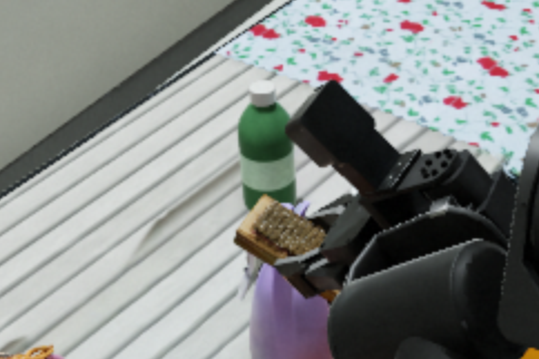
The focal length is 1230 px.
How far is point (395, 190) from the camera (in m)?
0.835
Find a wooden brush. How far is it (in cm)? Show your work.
Pixel: (272, 219)
Edge pixels: (265, 260), (293, 211)
Size in pixels = √((293 - 265)² + (260 - 211)²) = 56 px
True size ≈ 4.6 cm
Depth = focal length · true size / size in pixels = 1230 · 4.6 / 56 = 101.0 cm
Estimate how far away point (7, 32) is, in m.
2.641
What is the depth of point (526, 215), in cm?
59.4
